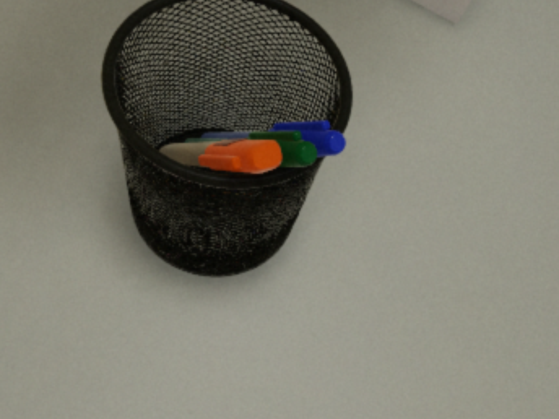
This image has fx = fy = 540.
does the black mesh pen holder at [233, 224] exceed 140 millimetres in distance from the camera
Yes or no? yes
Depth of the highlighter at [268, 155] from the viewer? approx. 162 millimetres
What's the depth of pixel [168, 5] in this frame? approx. 207 millimetres
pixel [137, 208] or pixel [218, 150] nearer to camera pixel [218, 150]
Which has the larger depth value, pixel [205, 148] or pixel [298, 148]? pixel [205, 148]
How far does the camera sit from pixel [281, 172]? approx. 179 millimetres
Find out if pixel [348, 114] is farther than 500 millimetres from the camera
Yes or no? no
